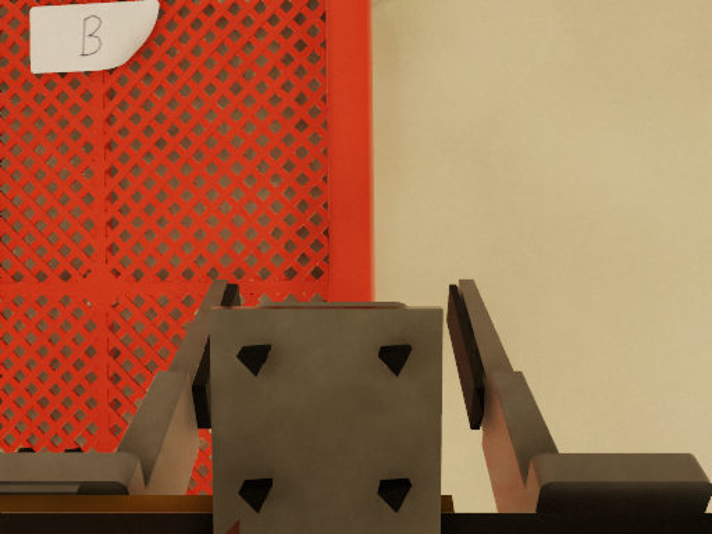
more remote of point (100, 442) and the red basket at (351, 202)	point (100, 442)
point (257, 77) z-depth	29.2 centimeters
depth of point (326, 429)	7.5 centimeters
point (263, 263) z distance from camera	29.2 centimeters
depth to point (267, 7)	29.1 centimeters
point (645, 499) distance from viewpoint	10.1 centimeters
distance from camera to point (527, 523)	8.8 centimeters
